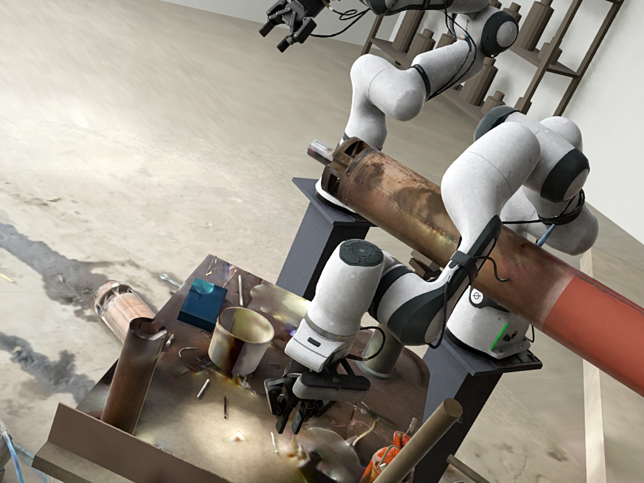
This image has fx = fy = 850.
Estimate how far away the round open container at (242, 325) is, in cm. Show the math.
True size: about 12.9 cm
Edge pixels: (223, 370), (253, 311)
Size in the image = sqrt((253 - 223)^2 + (370 - 311)^2) = 66 px
Distance from the camera = focal length * true size / size in the image = 850 * 12.9 / 66 = 166.1 cm
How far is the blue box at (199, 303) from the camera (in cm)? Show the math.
True size: about 7.3 cm
Edge pixels: (185, 298), (219, 311)
Size in the image = sqrt((219 - 185)^2 + (311 - 298)^2) = 36 px
Distance from the camera = focal length * true size / size in the image = 850 * 7.3 / 36 = 172.4 cm
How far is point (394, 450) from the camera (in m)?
1.383
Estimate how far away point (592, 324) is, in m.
1.448
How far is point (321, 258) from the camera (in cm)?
239.9
